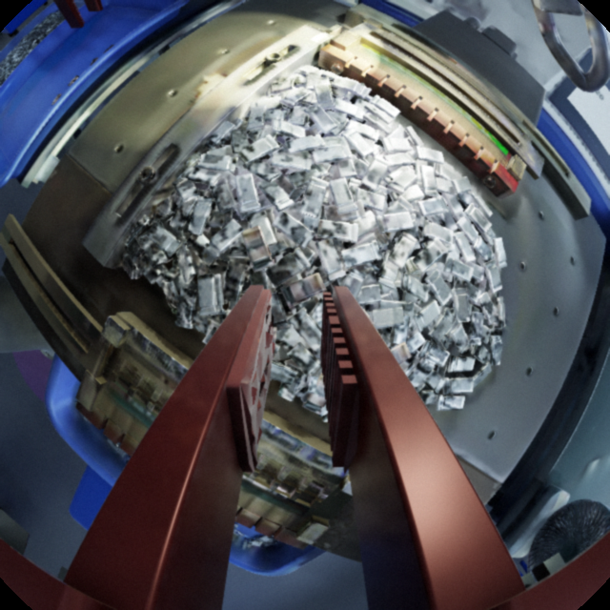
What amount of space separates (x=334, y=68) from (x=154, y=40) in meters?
0.276

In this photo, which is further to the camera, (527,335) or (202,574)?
(527,335)

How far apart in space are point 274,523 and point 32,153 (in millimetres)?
414

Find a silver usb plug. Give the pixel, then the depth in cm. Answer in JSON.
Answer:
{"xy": [342, 234], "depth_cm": 11.4}

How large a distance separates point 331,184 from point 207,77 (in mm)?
122

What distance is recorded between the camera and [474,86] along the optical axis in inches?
5.08

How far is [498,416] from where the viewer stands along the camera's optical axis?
0.140 m

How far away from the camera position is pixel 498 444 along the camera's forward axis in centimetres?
14.0

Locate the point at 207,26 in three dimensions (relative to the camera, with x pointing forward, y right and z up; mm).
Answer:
(134, -77, 219)

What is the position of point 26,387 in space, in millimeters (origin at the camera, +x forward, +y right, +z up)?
(822, -1316, -389)

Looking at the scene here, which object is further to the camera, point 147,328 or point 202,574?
point 147,328

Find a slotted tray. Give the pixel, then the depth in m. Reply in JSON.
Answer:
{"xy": [131, 356], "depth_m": 0.113}

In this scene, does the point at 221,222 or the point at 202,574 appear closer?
the point at 202,574

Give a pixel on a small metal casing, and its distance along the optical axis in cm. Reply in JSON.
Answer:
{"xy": [256, 257], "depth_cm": 10.7}

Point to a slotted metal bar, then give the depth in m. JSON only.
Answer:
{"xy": [557, 176], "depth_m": 0.136}

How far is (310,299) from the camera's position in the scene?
0.406 feet

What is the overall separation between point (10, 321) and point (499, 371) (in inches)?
28.26

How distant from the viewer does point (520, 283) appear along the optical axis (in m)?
0.143

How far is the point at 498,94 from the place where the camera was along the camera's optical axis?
13.0 centimetres

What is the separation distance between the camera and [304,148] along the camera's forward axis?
0.364 ft

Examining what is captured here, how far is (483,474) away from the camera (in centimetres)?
14.0
